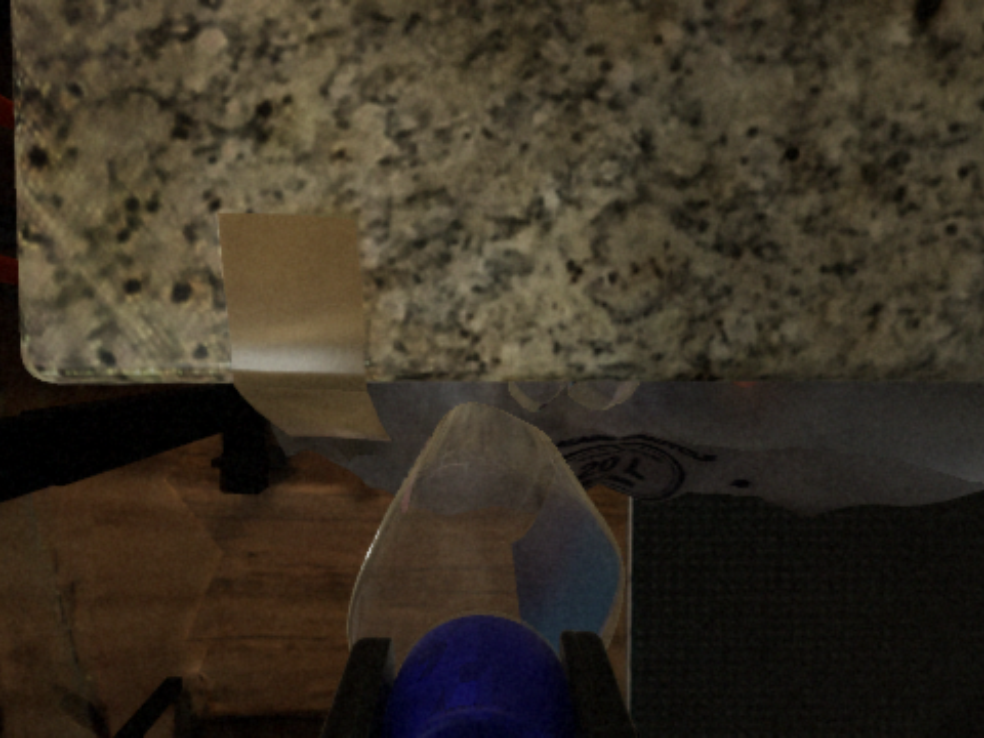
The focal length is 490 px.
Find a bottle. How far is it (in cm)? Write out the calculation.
Position in the image: (521, 515)
Opposite edges: (387, 512), (616, 626)
Span in the image = √((616 - 387)² + (626 - 512)²) = 256 px
Actual span ≈ 5.6 cm
Distance = focal length × actual span / span in the image = 490 × 5.6 / 256 = 10.7 cm
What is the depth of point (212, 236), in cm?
17.5
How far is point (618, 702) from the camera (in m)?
0.07
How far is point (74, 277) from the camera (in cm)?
17.6
